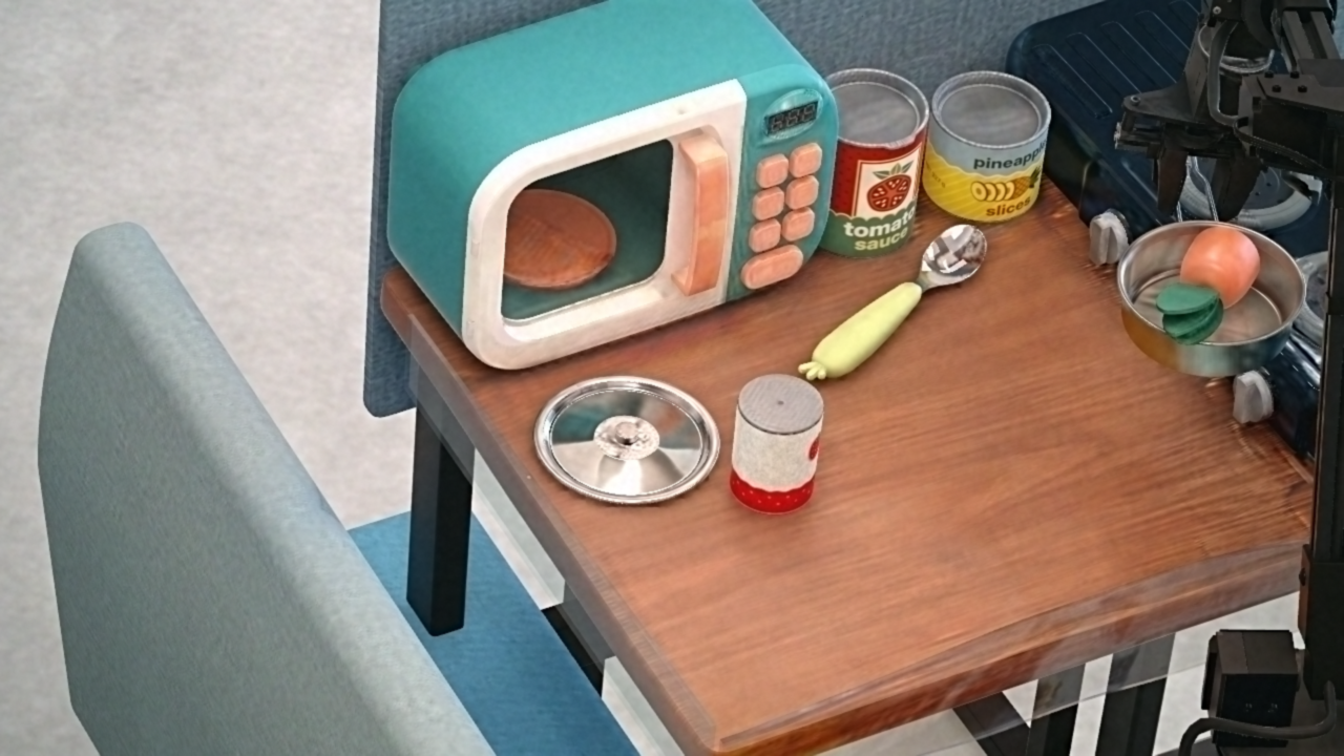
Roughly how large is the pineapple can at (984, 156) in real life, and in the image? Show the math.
Physical size ≈ 8.6 cm
Edges: (977, 222), (995, 71)
Size in the image = √((995 − 977)² + (222 − 71)²) = 152 px
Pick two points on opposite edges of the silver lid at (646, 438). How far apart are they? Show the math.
Physical size ≈ 9.9 cm
Edges: (533, 438), (720, 438)
Size in the image = 720 − 533 = 187 px
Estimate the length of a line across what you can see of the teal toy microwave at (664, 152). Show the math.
Physical size ≈ 25.0 cm
Edges: (388, 241), (833, 98)
Size in the image = √((833 − 388)² + (241 − 98)²) = 467 px
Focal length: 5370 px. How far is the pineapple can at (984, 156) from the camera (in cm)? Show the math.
Depth = focal length × physical size / size in the image = 5370 × 8.6 / 152 = 303.8 cm
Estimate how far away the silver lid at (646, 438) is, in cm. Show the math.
Depth = focal length × physical size / size in the image = 5370 × 9.9 / 187 = 284.3 cm
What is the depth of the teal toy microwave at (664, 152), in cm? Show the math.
Depth = focal length × physical size / size in the image = 5370 × 25.0 / 467 = 287.5 cm
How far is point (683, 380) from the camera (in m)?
2.880
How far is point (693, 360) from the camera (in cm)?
289.2
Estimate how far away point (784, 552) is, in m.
2.788
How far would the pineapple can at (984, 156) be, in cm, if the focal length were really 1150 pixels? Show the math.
Depth = focal length × physical size / size in the image = 1150 × 8.6 / 152 = 65.1 cm
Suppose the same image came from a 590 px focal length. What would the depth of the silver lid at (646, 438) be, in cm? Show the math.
Depth = focal length × physical size / size in the image = 590 × 9.9 / 187 = 31.2 cm
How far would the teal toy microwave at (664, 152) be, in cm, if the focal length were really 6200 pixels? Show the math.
Depth = focal length × physical size / size in the image = 6200 × 25.0 / 467 = 331.9 cm
